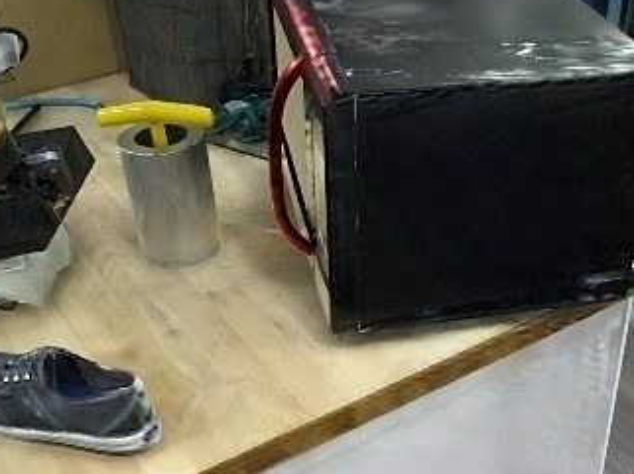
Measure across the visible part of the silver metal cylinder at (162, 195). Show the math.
True size ≈ 9.9 cm
Opposite edges: (130, 202), (212, 185)
Apparent size = √((212 − 130)² + (202 − 185)²) = 84 px
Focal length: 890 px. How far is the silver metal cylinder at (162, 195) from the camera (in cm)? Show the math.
Distance = focal length × true size / apparent size = 890 × 9.9 / 84 = 104.9 cm
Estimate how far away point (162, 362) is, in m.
0.953
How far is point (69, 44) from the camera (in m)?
1.552
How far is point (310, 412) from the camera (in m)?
0.884
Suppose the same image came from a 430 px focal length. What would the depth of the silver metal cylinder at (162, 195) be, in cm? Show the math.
Distance = focal length × true size / apparent size = 430 × 9.9 / 84 = 50.7 cm
